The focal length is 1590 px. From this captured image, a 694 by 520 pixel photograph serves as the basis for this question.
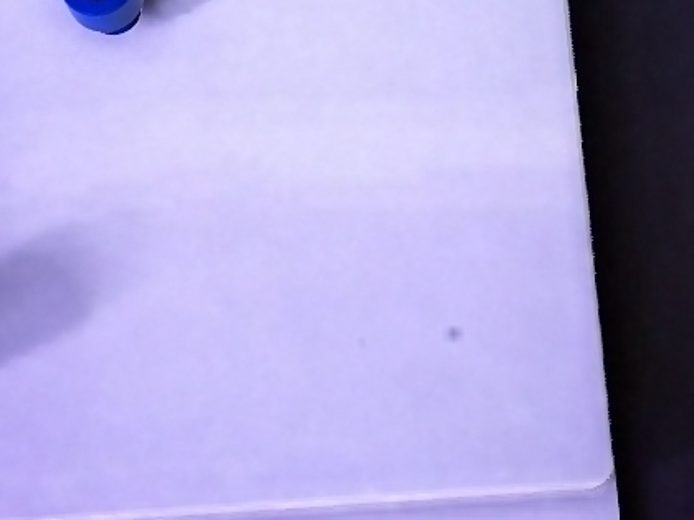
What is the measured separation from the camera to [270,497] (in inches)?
9.77

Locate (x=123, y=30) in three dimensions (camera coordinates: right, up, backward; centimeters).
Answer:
(-3.7, 3.8, -26.5)

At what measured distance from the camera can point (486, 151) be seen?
10.17 inches

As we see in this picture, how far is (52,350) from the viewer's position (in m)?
0.25

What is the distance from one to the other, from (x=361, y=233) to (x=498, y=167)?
0.081ft

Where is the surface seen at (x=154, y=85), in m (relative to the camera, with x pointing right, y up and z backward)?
(-0.032, 0.029, -0.262)

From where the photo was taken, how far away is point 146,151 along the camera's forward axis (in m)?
0.26

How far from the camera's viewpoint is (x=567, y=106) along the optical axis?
260 millimetres

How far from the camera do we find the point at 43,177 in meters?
0.26

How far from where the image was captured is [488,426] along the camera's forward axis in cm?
24.9

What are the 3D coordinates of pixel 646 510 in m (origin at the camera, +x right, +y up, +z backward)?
(0.050, -0.042, -0.266)

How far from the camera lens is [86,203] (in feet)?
0.85

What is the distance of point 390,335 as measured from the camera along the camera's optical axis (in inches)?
9.95

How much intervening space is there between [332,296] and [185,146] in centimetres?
3.5
